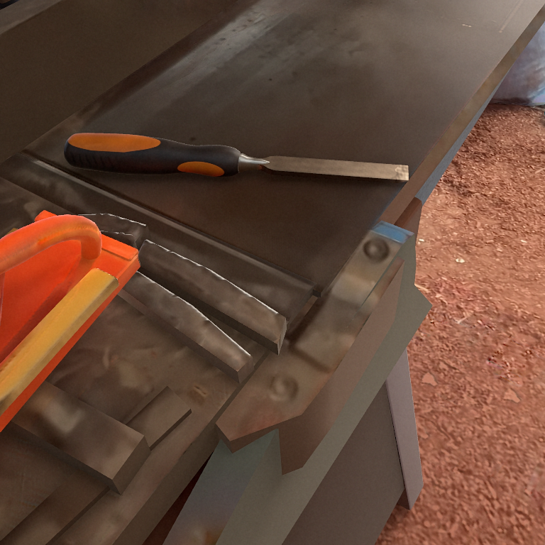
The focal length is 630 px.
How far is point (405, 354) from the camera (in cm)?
76.5
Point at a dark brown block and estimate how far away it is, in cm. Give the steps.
Position in the image: (72, 438)
Edge pixels: (19, 410), (117, 493)
Apparent size = √((117 − 19)² + (493 − 410)²) = 128 px
True size ≈ 7.2 cm
Distance = focal length × true size ÷ apparent size = 630 × 7.2 ÷ 128 = 35.4 cm
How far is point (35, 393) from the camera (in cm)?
35.6
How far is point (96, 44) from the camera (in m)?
0.567
